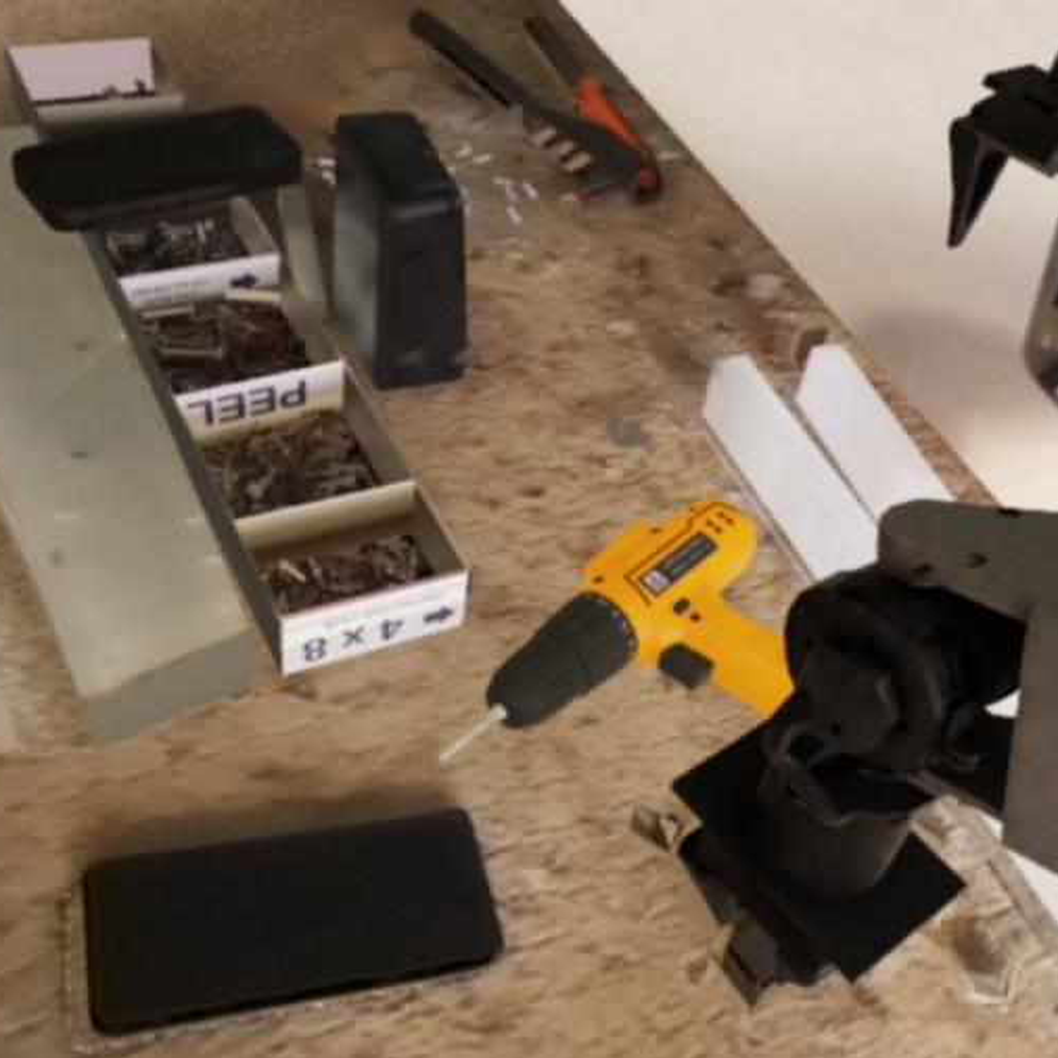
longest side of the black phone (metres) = 0.167
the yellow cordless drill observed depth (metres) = 0.687
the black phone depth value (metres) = 0.538
